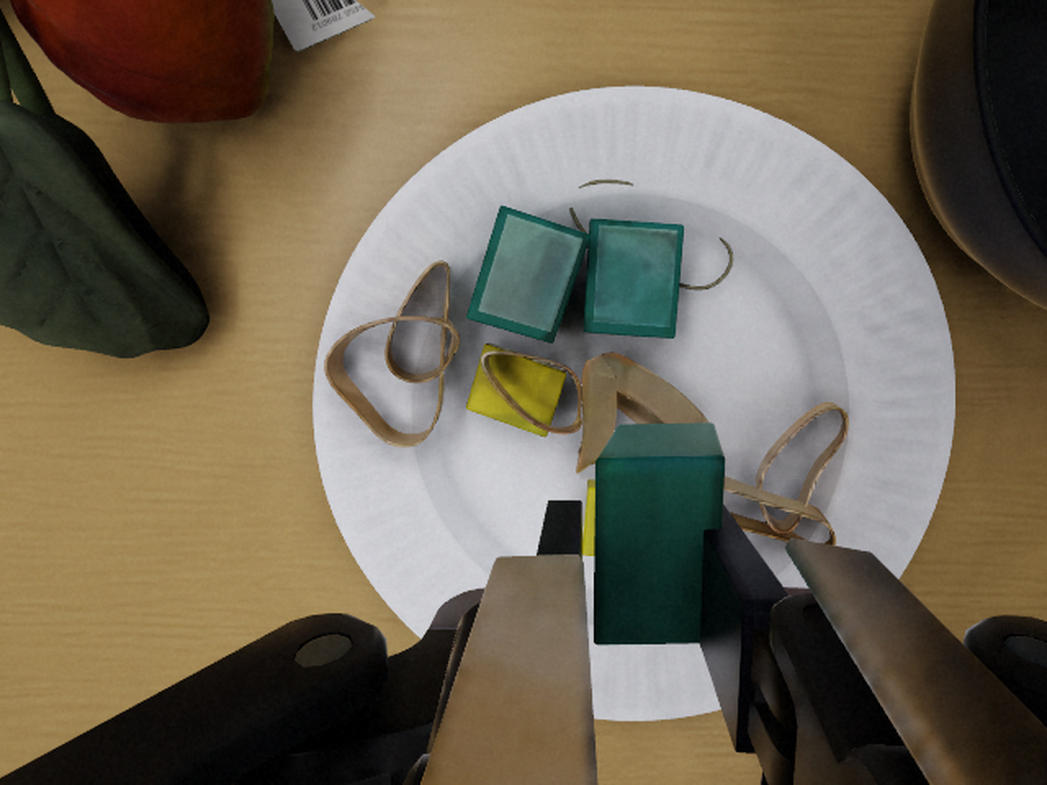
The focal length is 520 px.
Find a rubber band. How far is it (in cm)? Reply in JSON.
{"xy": [637, 385], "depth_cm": 18.3}
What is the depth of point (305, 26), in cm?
18.3
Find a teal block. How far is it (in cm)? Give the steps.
Position in the image: (665, 558)
Endpoints: (659, 423), (659, 643)
Apparent size = 643 - 423 = 220 px
Actual size ≈ 4.1 cm
Depth = focal length · actual size / apparent size = 520 · 4.1 / 220 = 9.7 cm
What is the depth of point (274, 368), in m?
0.201
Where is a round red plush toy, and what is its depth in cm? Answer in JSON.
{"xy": [26, 195], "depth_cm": 14.8}
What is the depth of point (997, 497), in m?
0.211
